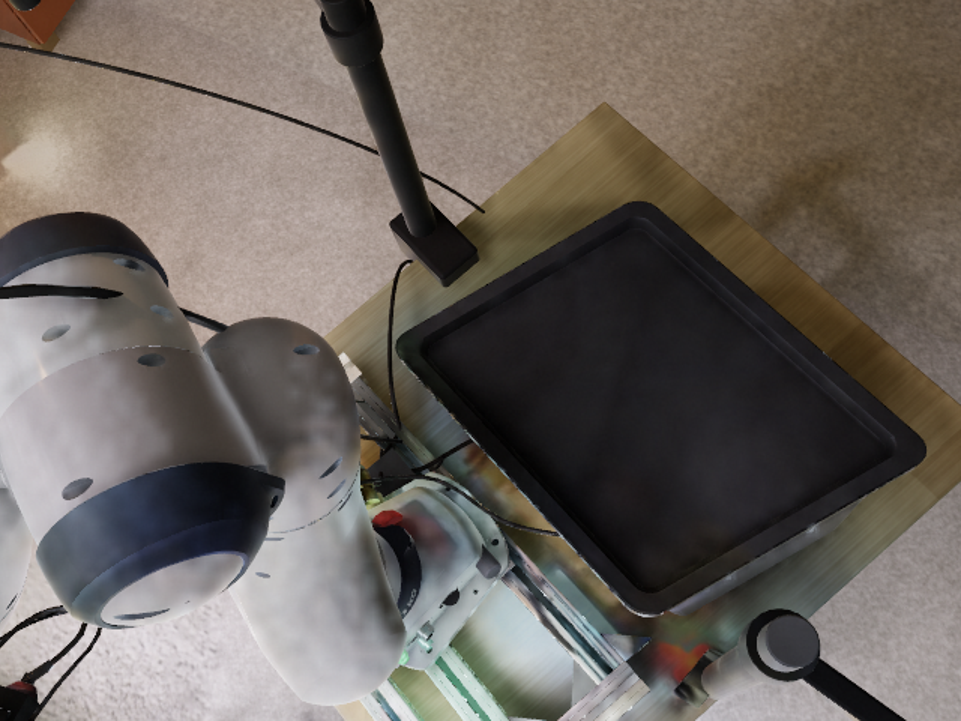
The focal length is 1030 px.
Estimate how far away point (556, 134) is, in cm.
211.7
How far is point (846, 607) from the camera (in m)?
1.72
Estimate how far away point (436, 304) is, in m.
1.28
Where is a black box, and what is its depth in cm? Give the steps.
Pixel: (638, 445)
Edges: (532, 258), (798, 550)
Size in the image = √((798 - 532)² + (550 - 258)²) = 395 px
True size ≈ 38.8 cm
Distance = focal length · true size / size in the image = 1030 · 38.8 / 395 = 101.2 cm
